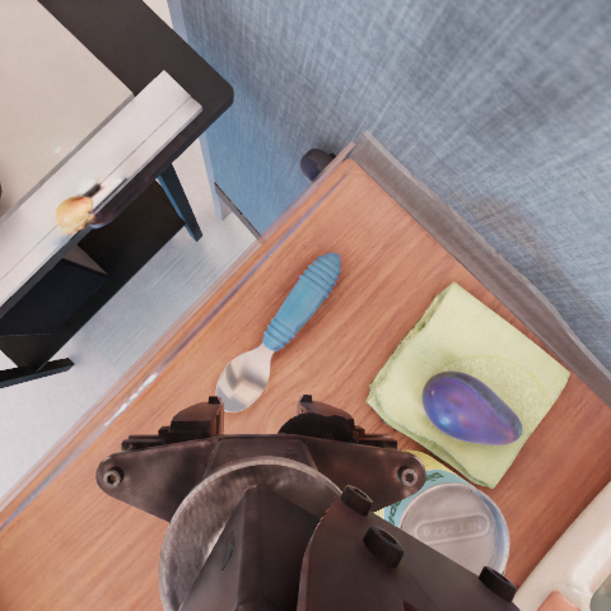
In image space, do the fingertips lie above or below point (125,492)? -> above
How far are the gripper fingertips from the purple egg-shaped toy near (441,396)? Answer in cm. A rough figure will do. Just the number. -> 12
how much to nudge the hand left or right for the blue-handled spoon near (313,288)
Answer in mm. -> 38 to the right
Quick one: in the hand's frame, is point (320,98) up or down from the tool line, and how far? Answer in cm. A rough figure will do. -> 22 up
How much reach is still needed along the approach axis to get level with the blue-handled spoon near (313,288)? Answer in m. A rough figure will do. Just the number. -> 0.06
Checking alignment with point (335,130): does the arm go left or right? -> right
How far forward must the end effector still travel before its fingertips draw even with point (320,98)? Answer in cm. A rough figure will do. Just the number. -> 7
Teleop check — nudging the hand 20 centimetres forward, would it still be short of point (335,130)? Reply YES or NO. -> NO
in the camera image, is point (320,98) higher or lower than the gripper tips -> higher
